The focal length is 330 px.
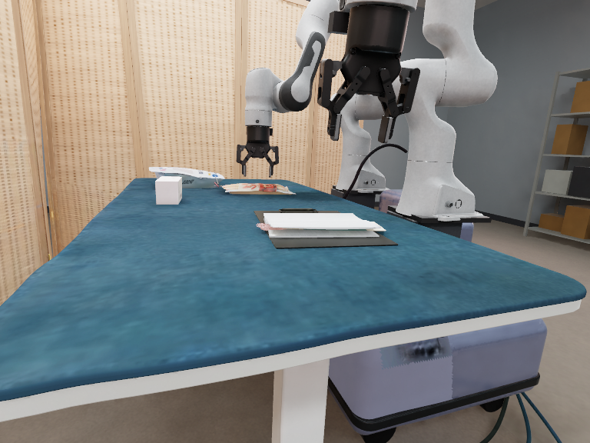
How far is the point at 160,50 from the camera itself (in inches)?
66.60

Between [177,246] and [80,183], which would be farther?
[80,183]

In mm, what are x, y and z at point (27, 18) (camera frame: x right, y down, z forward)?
(-1091, -828, 1351)

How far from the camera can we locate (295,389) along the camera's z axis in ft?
1.720

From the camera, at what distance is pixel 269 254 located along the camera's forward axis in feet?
1.704

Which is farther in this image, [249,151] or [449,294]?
[249,151]

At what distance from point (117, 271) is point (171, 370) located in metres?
0.218

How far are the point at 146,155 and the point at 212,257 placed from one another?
1.497m

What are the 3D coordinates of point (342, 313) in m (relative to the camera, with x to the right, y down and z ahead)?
(0.049, 0.095, 0.342)

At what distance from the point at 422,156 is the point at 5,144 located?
131.9cm

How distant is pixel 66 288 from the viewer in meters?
0.371

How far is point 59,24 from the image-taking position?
61.78 inches

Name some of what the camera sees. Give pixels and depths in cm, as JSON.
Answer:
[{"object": "small white box", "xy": [170, 185], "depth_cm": 87.6}, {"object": "black clipboard", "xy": [300, 242], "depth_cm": 57.9}, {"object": "notebook", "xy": [308, 222], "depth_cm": 65.7}]

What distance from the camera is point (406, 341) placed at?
342 millimetres

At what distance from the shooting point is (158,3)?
1642mm

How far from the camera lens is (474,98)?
794 millimetres

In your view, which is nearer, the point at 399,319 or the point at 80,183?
the point at 399,319

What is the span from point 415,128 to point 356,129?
0.475 m
